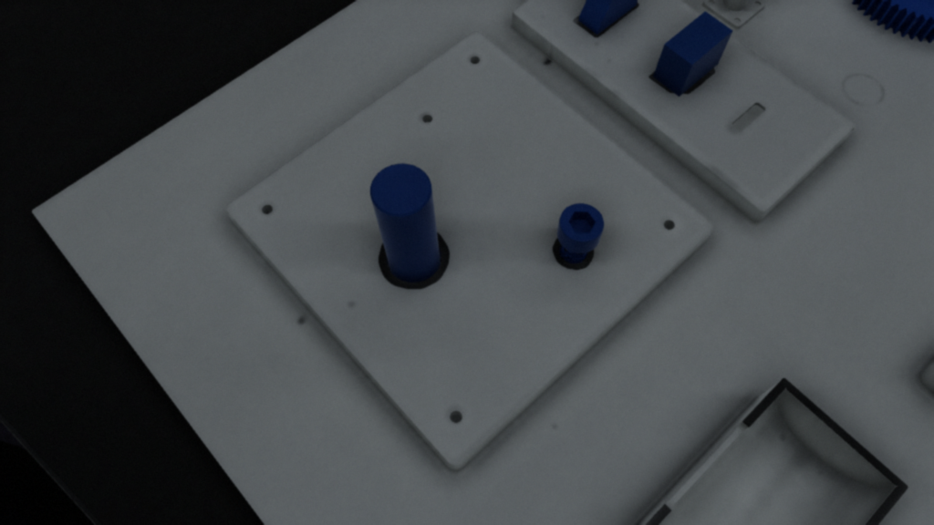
the small blue fastener measured width (inches): 0.5
viewer distance to the blue peg (inches): 7.3
the blue peg span across (inches): 0.6
3D distance between the small blue fastener @ (582, 219) and the blue peg @ (406, 205) (inches): 2.2
